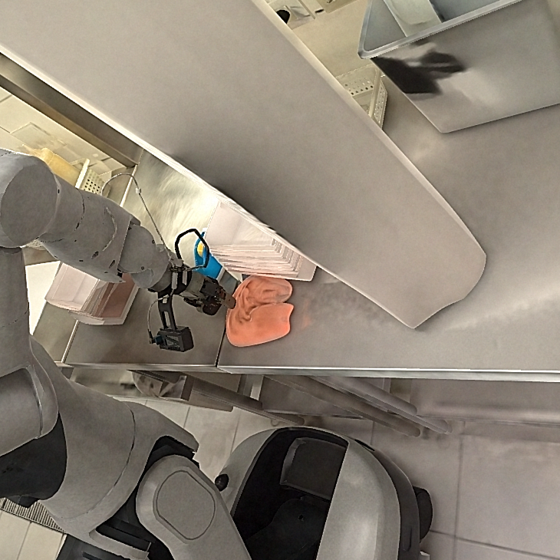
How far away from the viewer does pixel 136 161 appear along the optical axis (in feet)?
5.37

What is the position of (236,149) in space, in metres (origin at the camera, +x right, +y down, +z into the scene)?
(-0.039, -0.118, 0.506)

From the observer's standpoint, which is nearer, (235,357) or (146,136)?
(146,136)

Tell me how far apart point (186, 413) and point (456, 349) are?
182.9 cm

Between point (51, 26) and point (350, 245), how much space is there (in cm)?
36.7

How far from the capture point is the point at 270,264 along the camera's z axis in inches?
38.10

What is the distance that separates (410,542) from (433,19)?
117.2 centimetres

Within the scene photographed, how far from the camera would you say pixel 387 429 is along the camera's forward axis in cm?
177.1

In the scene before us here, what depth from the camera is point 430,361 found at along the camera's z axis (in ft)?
2.55

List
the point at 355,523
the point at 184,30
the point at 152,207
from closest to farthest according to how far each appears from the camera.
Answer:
the point at 184,30
the point at 355,523
the point at 152,207

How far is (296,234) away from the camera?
59.6 cm

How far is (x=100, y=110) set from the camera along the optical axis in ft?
1.49

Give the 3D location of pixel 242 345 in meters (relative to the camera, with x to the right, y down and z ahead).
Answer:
(-0.066, 0.118, 1.033)

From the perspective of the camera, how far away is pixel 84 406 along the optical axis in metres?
0.99

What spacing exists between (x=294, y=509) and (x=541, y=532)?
634 millimetres

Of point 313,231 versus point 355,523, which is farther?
point 355,523

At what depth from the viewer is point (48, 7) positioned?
382mm
